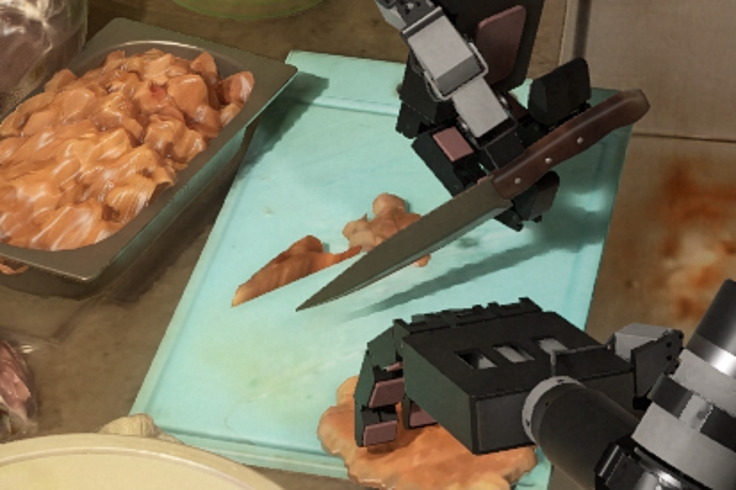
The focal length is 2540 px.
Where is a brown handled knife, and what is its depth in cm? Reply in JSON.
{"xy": [626, 111], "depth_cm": 185.8}
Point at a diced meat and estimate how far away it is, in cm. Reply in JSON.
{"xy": [189, 100], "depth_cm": 203.0}
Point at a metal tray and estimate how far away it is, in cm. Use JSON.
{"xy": [70, 277], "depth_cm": 186.7}
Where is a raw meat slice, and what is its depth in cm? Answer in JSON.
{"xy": [269, 277], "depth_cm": 193.6}
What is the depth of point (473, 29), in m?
1.89
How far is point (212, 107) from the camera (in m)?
2.07
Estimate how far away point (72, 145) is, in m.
1.94
